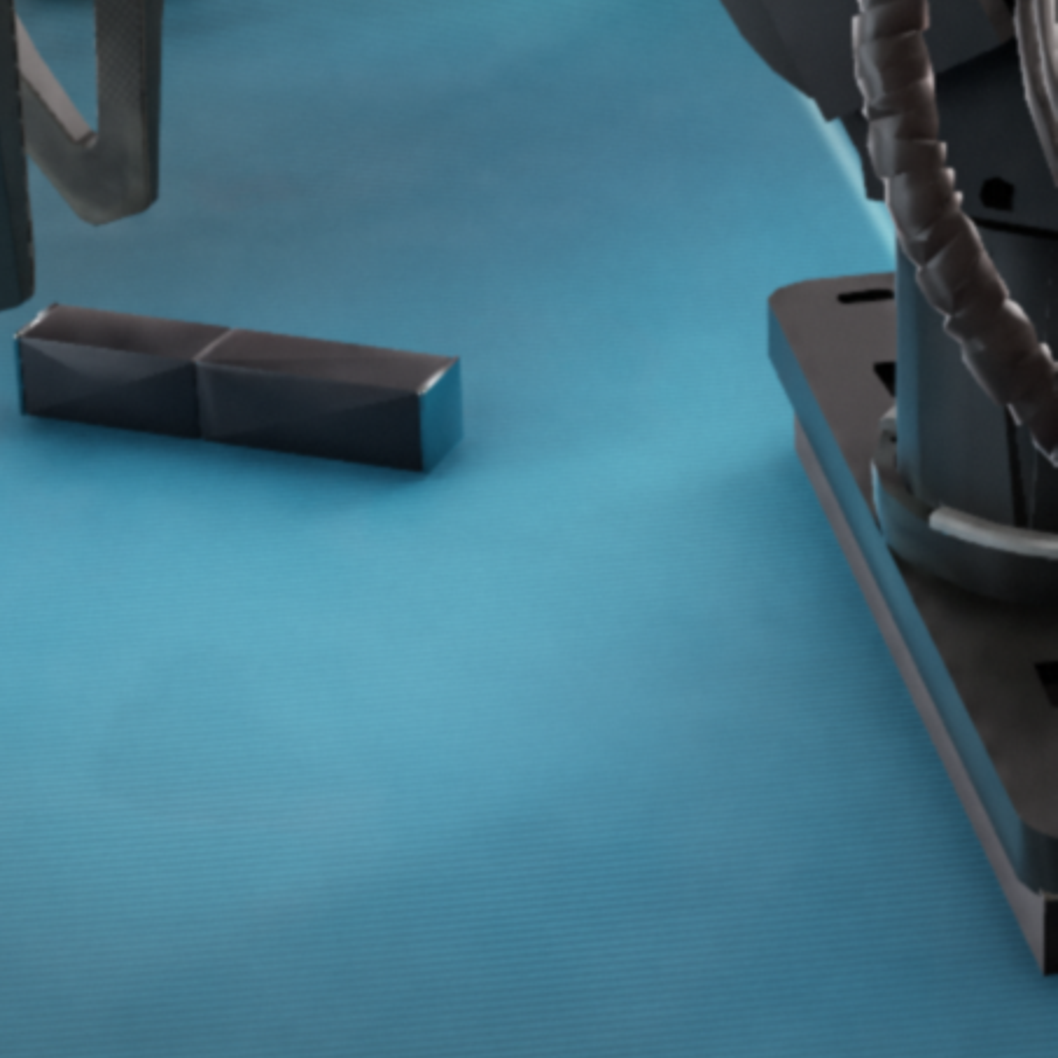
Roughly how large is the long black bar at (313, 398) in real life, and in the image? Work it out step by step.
Actual size ≈ 4.5 cm
Edges: (214, 386), (462, 417)
Size in the image = √((462 − 214)² + (417 − 386)²) = 250 px
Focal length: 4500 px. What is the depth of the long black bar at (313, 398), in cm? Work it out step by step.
Depth = focal length × actual size / size in the image = 4500 × 4.5 / 250 = 81.0 cm
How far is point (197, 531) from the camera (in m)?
0.779
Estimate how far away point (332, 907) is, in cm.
66.1
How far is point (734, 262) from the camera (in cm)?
87.1
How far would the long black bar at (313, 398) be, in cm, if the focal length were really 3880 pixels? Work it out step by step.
Depth = focal length × actual size / size in the image = 3880 × 4.5 / 250 = 69.8 cm
